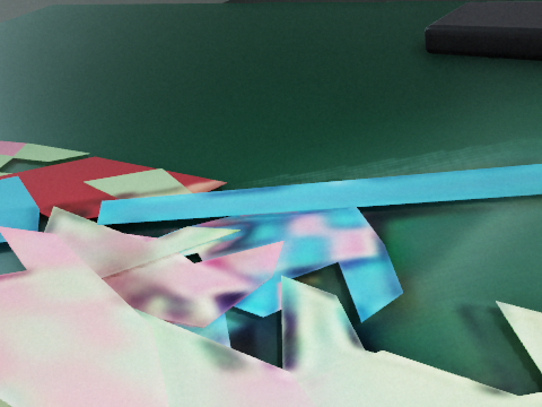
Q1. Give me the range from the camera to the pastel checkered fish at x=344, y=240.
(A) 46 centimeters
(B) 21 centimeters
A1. B

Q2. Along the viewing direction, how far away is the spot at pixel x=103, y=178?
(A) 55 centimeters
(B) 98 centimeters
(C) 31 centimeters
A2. C

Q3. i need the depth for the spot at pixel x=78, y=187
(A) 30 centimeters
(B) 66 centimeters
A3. A

